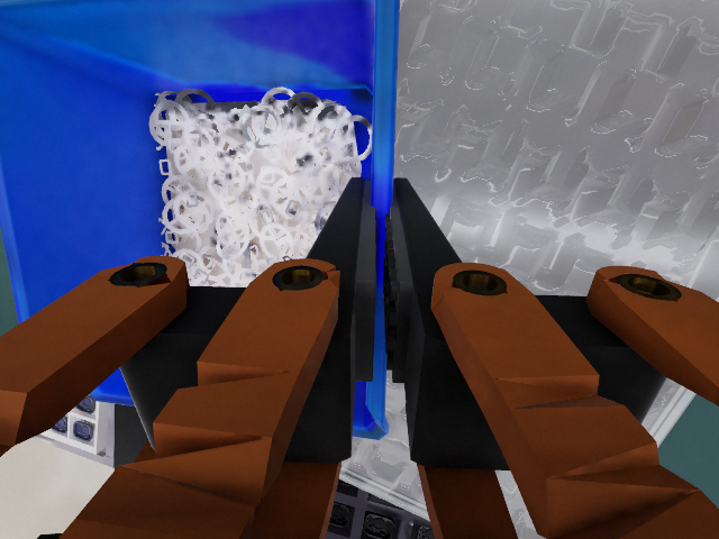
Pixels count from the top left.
Could you estimate how far pixel x=44, y=2 is from the camera? Spell it out. -> Nine centimetres
From this vantage point, how far off is the white tray at x=101, y=429? Spell it out. -> Eighty-six centimetres
From where the camera stands, is pixel x=45, y=243 or the case at x=373, y=522 closer? -> Pixel x=45, y=243
What distance separates the white ring at x=244, y=113 from the camera? Spell it out. -> Fourteen centimetres
Which one's further back, pixel x=353, y=509 or pixel x=130, y=413? -> Pixel x=130, y=413
What is the depth value of pixel x=193, y=140? Spell it out. -> Fourteen centimetres
